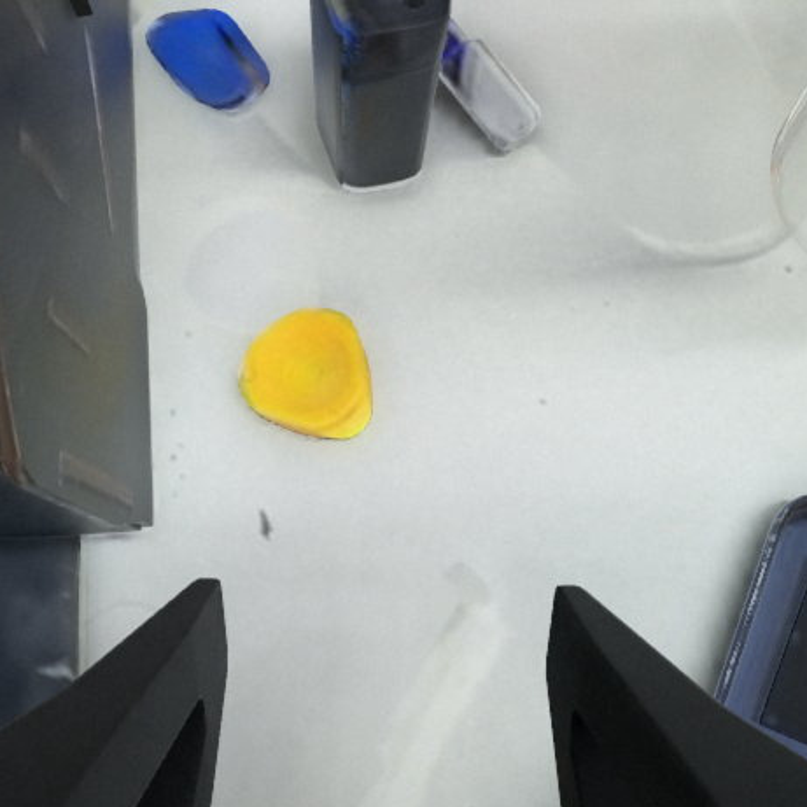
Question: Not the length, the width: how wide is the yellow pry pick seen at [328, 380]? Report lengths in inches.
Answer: 1.2 inches.

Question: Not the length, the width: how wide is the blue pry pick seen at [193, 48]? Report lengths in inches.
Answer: 0.8 inches.

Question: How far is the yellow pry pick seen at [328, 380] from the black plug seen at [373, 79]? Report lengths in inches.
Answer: 2.5 inches.

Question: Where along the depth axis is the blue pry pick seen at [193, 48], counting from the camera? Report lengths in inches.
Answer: 9.0 inches.

